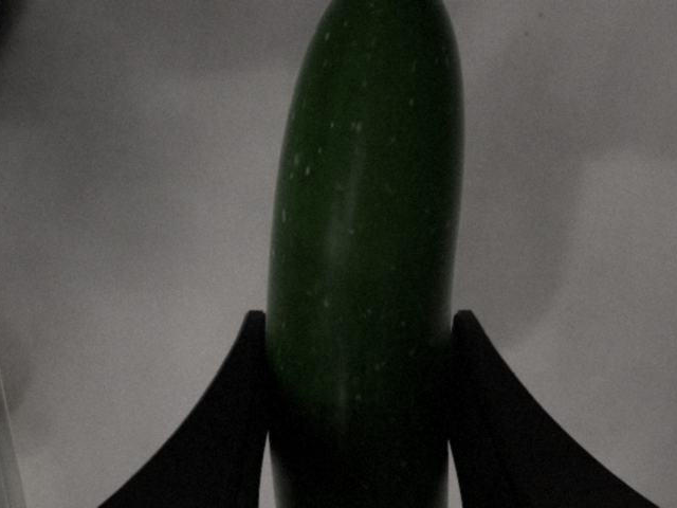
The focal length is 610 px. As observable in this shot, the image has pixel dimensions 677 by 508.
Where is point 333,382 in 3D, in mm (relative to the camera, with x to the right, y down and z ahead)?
(-1, 24, 116)

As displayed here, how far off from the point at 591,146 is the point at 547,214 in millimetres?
27

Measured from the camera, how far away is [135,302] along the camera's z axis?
0.229 metres

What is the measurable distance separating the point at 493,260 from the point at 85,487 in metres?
0.192

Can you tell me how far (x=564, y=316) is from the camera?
229mm

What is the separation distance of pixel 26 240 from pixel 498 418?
7.16 inches

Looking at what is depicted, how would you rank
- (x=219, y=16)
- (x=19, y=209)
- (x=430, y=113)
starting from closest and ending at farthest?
(x=430, y=113)
(x=219, y=16)
(x=19, y=209)

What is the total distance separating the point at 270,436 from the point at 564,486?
66 mm

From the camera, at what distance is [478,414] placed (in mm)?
118

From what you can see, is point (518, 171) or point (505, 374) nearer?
point (505, 374)

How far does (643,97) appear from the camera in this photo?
0.663ft

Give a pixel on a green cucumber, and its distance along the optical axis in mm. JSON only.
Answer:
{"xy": [346, 174], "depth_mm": 107}

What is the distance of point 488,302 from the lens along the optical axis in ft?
0.745

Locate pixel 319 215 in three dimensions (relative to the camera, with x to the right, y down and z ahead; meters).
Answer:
(-0.003, -0.007, 0.110)

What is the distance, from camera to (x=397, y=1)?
10.6 centimetres

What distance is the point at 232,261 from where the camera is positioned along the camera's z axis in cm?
22.3

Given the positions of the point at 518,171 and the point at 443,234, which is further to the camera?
the point at 518,171

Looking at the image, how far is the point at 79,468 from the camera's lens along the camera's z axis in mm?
254
